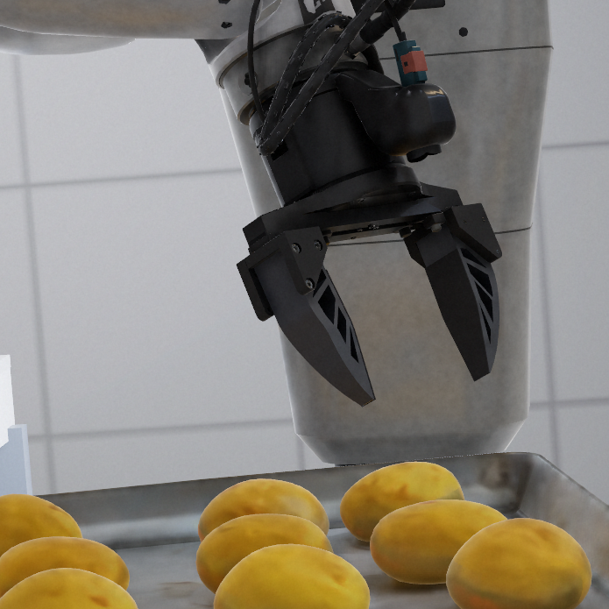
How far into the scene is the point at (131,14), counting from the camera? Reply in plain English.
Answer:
1.27 m, roughly.
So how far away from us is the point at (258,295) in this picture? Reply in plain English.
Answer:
Estimated at 1.20 m.
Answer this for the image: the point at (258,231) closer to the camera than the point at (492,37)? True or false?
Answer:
true
